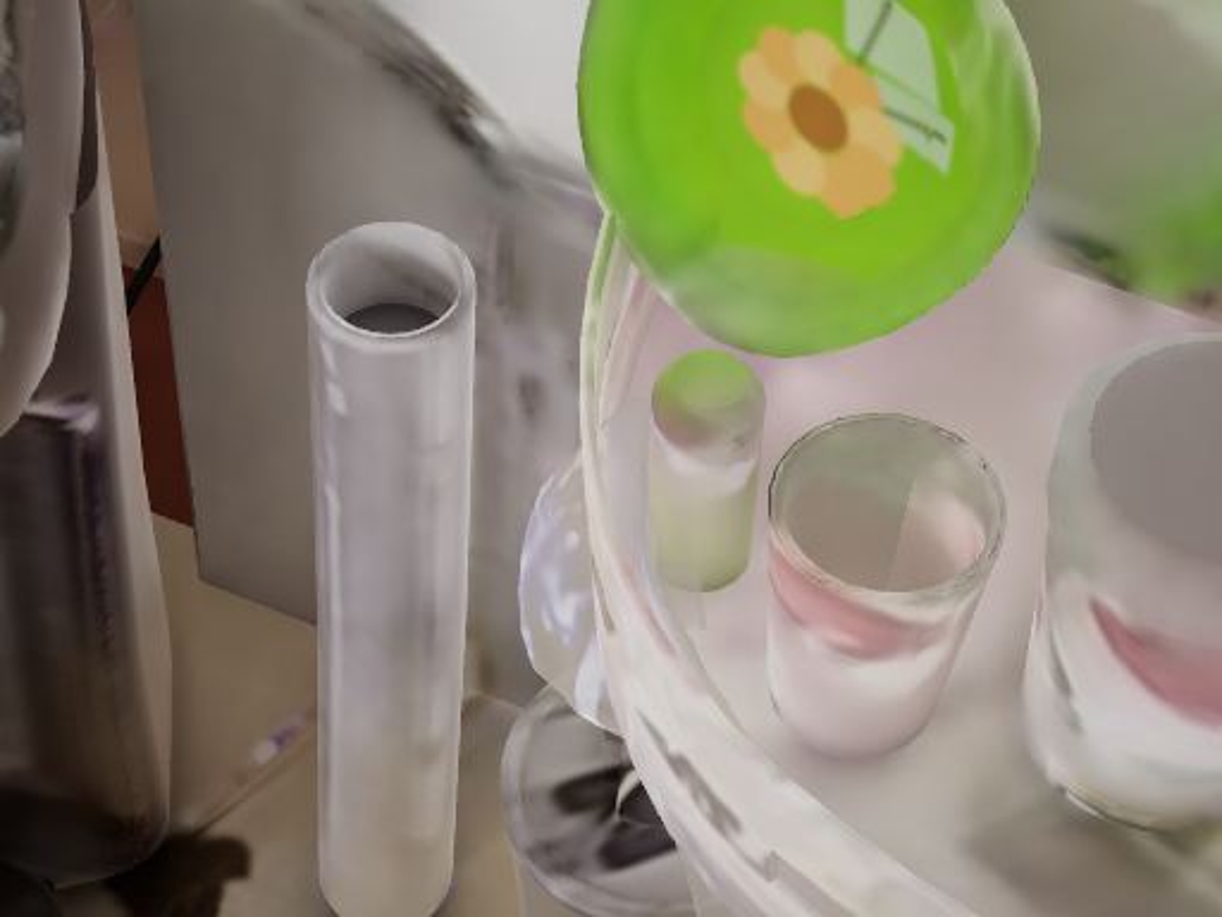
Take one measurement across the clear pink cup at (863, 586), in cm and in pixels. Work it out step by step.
Real size ≈ 4.8 cm
Endpoints: (768, 586), (985, 586)
Apparent size = 985 - 768 = 217 px
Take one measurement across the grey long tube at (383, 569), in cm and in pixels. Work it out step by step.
Real size ≈ 4.4 cm
Endpoints: (315, 569), (467, 569)
Apparent size = 467 - 315 = 152 px
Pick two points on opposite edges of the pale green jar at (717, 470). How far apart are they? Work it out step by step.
Real size ≈ 2.6 cm
Endpoints: (646, 465), (758, 474)
Apparent size = √((758 - 646)² + (474 - 465)²) = 112 px
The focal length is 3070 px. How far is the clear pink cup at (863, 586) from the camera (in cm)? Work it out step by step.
Distance from the camera = focal length × real size / apparent size = 3070 × 4.8 / 217 = 67.9 cm
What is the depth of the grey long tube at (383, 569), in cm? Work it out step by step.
Distance from the camera = focal length × real size / apparent size = 3070 × 4.4 / 152 = 88.9 cm
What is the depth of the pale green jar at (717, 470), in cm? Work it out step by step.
Distance from the camera = focal length × real size / apparent size = 3070 × 2.6 / 112 = 71.3 cm
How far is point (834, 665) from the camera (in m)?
0.673
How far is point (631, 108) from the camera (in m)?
0.738
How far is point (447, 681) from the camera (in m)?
0.924
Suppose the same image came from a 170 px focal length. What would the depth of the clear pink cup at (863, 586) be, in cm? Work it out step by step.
Distance from the camera = focal length × real size / apparent size = 170 × 4.8 / 217 = 3.8 cm
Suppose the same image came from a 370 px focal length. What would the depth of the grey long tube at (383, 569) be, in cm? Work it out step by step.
Distance from the camera = focal length × real size / apparent size = 370 × 4.4 / 152 = 10.7 cm
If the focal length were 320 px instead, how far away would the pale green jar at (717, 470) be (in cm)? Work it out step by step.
Distance from the camera = focal length × real size / apparent size = 320 × 2.6 / 112 = 7.4 cm
